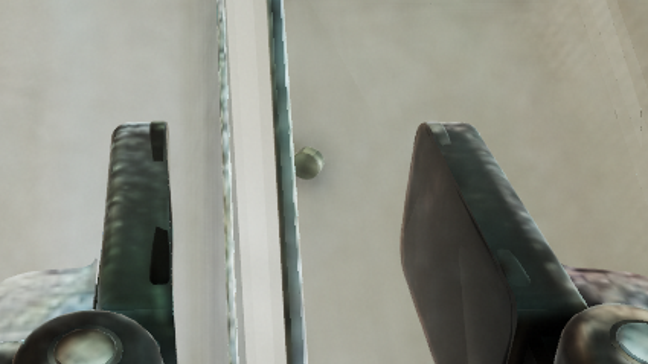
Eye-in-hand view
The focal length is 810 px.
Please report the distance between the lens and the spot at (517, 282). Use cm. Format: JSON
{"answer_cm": 7.7}
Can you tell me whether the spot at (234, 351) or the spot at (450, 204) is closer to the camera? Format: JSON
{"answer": "spot at (450, 204)"}
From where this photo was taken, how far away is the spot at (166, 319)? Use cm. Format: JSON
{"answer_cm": 7.0}
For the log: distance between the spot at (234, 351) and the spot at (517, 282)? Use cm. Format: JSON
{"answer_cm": 15.7}
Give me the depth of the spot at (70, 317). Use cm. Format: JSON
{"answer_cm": 6.3}
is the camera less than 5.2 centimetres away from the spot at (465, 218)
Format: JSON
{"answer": false}
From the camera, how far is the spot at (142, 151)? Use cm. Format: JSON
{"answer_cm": 9.1}
